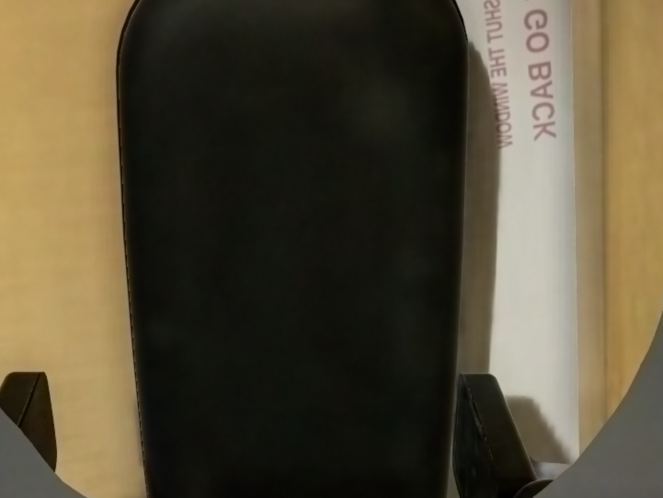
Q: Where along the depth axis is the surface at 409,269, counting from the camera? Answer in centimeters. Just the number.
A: 18
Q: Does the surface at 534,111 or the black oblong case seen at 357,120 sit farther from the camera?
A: surface at 534,111
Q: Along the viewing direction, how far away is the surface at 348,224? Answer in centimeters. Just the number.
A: 18
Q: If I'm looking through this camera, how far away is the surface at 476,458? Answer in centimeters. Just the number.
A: 17
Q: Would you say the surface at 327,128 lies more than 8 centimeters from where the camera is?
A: yes
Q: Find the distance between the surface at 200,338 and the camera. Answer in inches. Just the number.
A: 7
